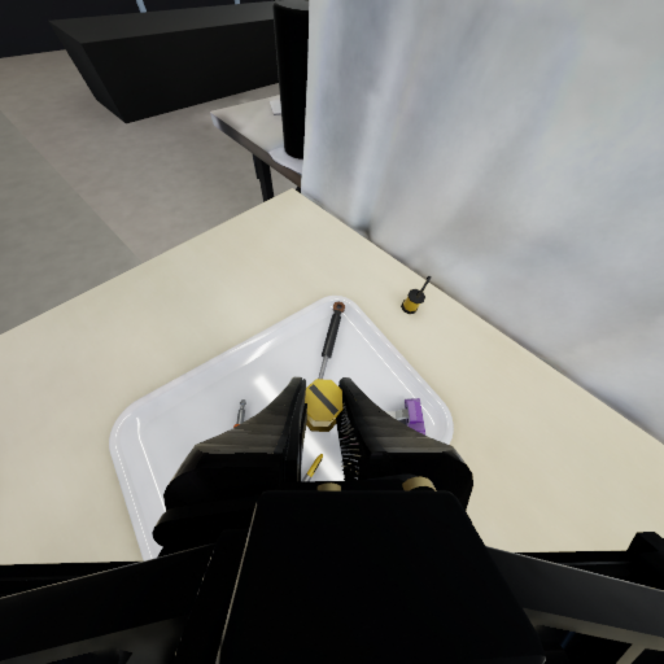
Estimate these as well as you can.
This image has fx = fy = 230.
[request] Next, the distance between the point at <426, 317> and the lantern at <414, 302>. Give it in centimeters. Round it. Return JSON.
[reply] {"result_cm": 3}
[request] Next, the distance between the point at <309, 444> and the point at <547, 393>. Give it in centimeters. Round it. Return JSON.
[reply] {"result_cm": 27}
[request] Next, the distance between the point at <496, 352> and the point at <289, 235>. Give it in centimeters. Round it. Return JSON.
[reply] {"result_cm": 31}
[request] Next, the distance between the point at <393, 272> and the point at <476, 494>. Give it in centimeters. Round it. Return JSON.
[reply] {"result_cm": 26}
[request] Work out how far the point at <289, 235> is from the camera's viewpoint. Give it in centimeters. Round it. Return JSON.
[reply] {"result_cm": 33}
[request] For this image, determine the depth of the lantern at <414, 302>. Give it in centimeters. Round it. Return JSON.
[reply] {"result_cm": 27}
